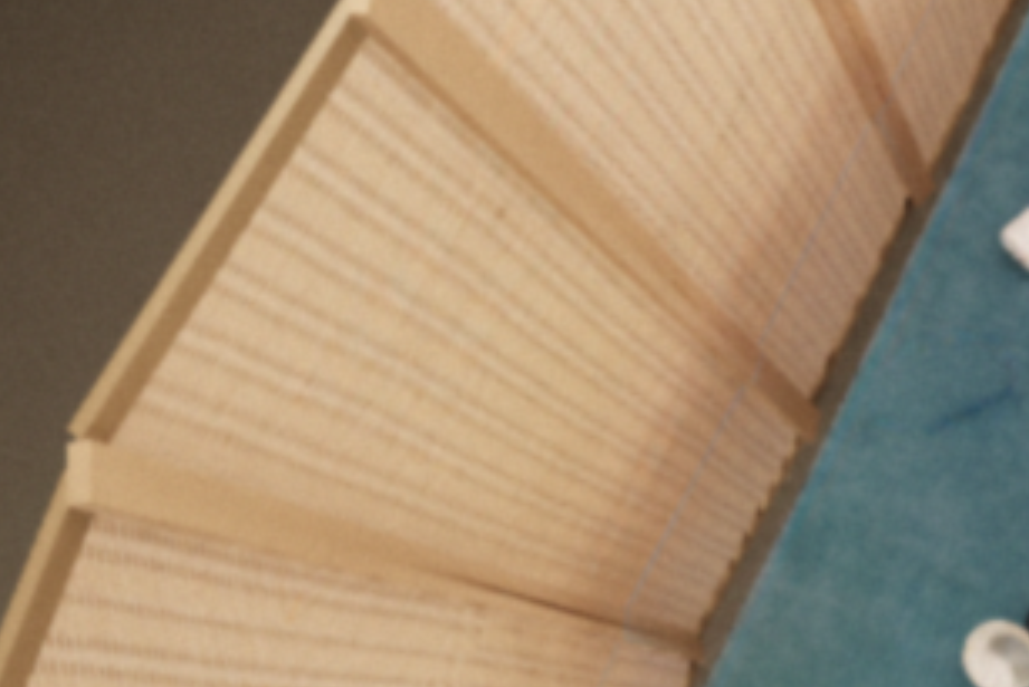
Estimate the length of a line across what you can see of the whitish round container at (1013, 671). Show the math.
Real span ~ 8.5 cm
Edges: (975, 686), (1028, 633)
Apparent span = sqrt((1028 - 975)**2 + (686 - 633)**2) = 75 px
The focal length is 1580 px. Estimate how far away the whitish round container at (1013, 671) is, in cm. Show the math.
Distance from the camera = focal length * real span / apparent span = 1580 * 8.5 / 75 = 179.1 cm
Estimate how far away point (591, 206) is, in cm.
161.3
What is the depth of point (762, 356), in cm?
228.5
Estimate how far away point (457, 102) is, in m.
1.315
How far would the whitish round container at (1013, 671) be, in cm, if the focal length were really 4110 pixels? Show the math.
Distance from the camera = focal length * real span / apparent span = 4110 * 8.5 / 75 = 465.8 cm
